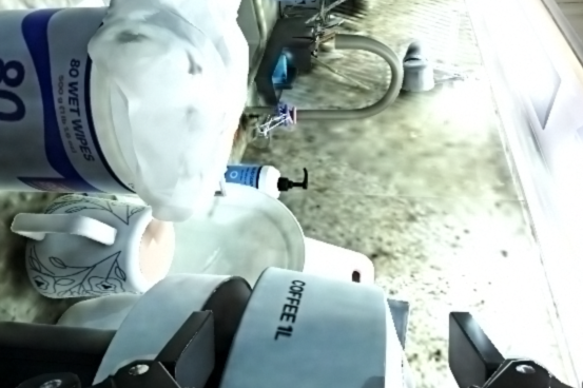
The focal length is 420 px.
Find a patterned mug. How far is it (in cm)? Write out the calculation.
Pixel: (57, 260)
Edge pixels: (90, 197), (97, 294)
Apparent size = sqrt((97 - 90)^2 + (294 - 197)^2) = 97 px
Actual size ≈ 9.2 cm
Distance = focal length * actual size / apparent size = 420 * 9.2 / 97 = 39.8 cm
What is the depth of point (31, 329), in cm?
23.8
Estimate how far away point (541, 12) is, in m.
0.72
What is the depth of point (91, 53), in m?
0.15
